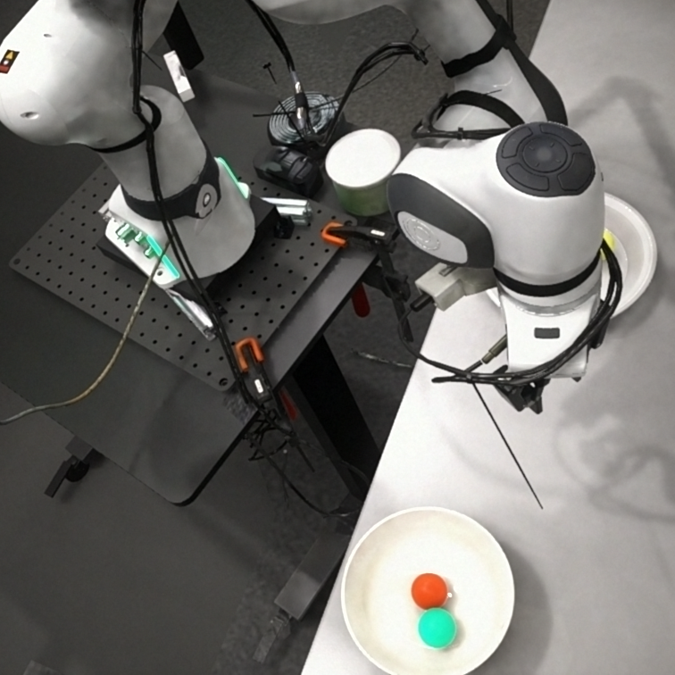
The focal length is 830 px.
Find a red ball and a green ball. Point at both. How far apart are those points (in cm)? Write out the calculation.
Red ball: at (432, 595), depth ≈ 87.4 cm
Green ball: at (444, 626), depth ≈ 85.2 cm
Offset in the image plane ≈ 2.7 cm
Depth offset = 87.4 - 85.2 = 2.2 cm
Straight-line distance = sqrt(offset in the image plane^2 + depth offset^2) = sqrt(2.7^2 + 2.2^2) = 3.5 cm
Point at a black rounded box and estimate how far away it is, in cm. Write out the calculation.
Pixel: (288, 164)
Edges: (255, 155), (323, 183)
Size in the image = sqrt((323 - 255)^2 + (183 - 155)^2) = 74 px
True size ≈ 11.0 cm
Distance from the camera = focal length * true size / size in the image = 830 * 11.0 / 74 = 123.4 cm
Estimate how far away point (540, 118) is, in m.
0.686
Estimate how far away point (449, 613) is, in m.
0.869
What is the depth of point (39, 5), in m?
0.806
